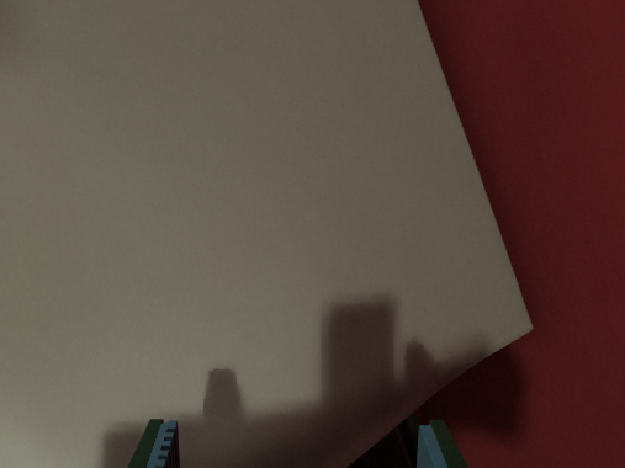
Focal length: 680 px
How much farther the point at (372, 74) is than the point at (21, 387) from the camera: 148 millimetres.
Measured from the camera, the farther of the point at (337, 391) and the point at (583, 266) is the point at (583, 266).
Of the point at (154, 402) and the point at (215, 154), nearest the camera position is the point at (154, 402).
